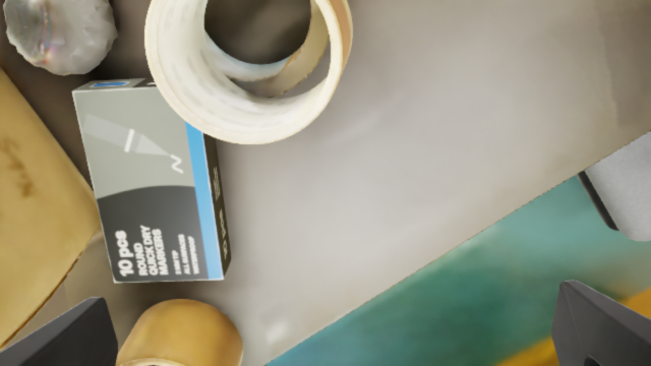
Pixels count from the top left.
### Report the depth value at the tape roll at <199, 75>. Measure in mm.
It's 302 mm away.

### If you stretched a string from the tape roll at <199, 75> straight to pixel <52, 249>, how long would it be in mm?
Looks like 144 mm.

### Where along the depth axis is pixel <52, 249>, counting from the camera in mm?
Looks like 349 mm.

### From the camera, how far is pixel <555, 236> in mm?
Approximately 1258 mm.

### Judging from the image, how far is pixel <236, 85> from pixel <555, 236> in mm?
Just about 1085 mm.

